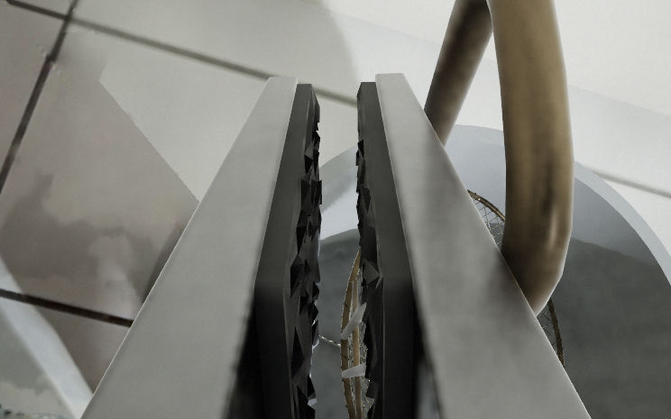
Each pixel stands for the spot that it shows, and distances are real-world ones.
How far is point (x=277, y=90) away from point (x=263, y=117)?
They're about 1 cm apart.
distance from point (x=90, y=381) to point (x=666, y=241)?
Around 69 cm.
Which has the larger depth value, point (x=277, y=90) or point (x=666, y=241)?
My answer is point (x=666, y=241).
